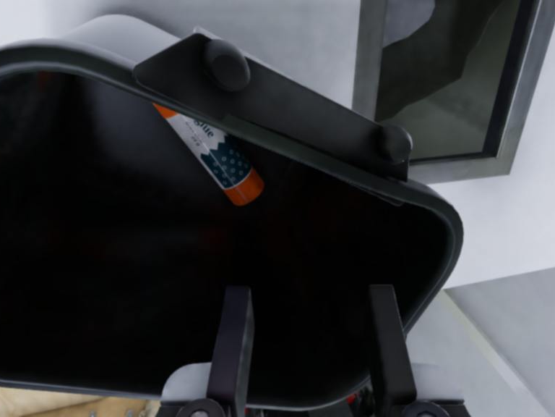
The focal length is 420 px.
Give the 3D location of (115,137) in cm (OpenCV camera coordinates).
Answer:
(-10.7, -4.7, 28.7)

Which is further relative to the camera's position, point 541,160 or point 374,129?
point 541,160

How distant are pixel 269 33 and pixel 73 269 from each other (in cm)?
18.4

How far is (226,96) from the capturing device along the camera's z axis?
12.7cm

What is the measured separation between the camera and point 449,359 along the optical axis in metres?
1.54

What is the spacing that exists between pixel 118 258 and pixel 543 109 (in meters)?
0.36

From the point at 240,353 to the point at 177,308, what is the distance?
0.12 m

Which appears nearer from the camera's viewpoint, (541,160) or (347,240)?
(347,240)

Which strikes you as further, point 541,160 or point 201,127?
point 541,160

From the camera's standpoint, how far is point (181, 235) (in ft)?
0.92

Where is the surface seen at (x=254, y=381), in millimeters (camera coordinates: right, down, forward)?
(-11, 83, 205)

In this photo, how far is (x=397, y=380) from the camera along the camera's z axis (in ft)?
0.34

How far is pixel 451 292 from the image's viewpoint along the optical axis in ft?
4.86

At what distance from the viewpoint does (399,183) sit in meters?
0.16

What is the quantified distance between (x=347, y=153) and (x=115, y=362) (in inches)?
5.03

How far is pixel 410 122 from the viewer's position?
684 millimetres

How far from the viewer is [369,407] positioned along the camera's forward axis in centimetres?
75.5
